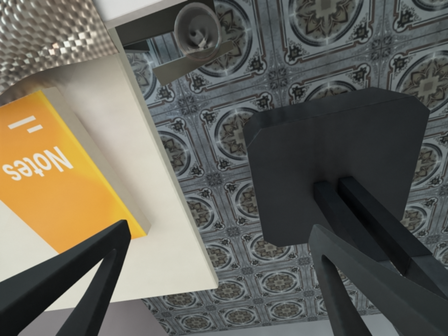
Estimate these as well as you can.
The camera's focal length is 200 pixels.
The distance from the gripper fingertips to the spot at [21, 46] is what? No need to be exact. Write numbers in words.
nineteen centimetres
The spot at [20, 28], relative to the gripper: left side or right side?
left
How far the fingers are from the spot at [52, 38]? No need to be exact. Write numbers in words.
eighteen centimetres
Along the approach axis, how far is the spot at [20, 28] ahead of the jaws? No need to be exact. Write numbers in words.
nine centimetres
